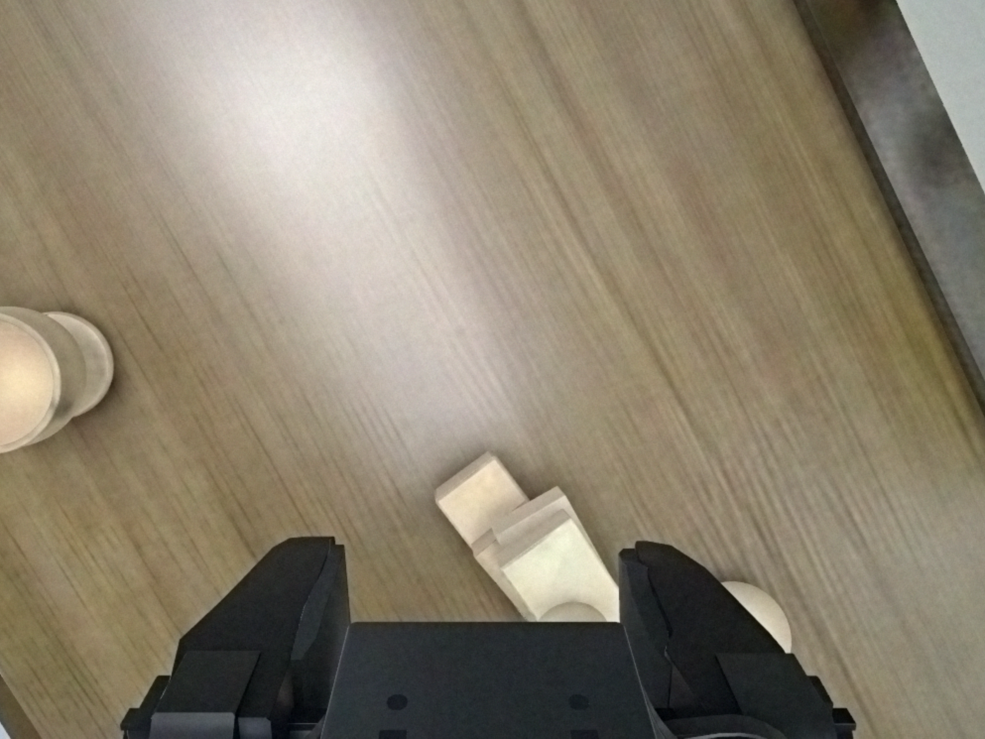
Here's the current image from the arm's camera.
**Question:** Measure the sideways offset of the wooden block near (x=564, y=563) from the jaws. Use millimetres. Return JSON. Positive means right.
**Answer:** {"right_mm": 30}

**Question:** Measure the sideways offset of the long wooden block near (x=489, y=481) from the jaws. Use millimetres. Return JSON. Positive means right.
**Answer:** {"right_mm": 4}

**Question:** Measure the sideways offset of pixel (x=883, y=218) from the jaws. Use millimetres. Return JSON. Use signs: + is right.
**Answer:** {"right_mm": 174}

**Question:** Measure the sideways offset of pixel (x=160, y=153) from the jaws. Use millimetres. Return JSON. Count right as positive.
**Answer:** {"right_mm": -124}

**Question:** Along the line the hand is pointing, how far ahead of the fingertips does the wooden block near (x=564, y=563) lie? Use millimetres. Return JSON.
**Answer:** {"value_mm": 112}

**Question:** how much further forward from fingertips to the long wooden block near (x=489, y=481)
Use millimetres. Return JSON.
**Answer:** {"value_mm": 156}

